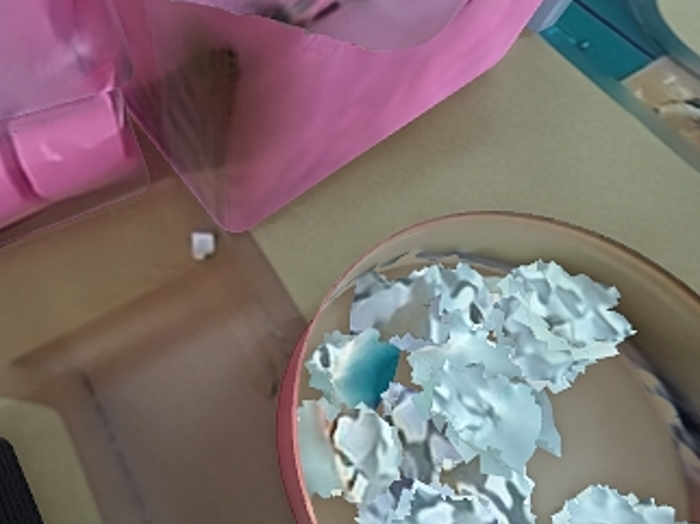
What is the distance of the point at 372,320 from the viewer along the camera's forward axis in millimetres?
340

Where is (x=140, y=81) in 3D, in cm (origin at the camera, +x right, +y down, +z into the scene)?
(-16.1, -13.6, 29.7)

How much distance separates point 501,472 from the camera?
0.300m

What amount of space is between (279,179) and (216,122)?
0.280 feet

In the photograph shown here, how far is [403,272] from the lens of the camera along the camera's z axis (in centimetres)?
38.5

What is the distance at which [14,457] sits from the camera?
0.238 m

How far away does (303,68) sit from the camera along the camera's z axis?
0.237 metres

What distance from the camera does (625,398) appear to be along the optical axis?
1.276 feet

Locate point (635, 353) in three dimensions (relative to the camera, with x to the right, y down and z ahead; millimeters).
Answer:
(188, 68, 391)

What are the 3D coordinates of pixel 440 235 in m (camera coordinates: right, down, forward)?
(0.053, -0.017, 0.348)

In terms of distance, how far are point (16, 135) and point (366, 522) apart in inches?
12.96

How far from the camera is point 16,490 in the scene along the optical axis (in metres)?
0.217

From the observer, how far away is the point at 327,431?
0.288 metres

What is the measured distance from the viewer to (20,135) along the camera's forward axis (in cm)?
23.0

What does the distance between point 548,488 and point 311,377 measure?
17.4 centimetres
